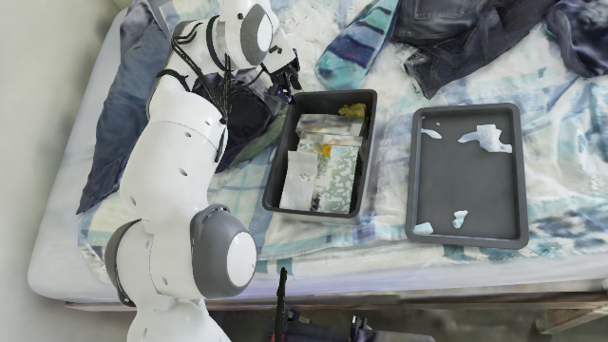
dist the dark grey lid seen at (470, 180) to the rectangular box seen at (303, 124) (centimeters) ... 45
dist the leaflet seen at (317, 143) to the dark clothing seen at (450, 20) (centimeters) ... 51
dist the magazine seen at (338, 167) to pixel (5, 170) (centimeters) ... 111
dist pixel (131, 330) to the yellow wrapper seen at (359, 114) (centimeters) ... 73
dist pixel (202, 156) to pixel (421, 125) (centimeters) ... 68
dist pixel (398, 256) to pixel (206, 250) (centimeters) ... 54
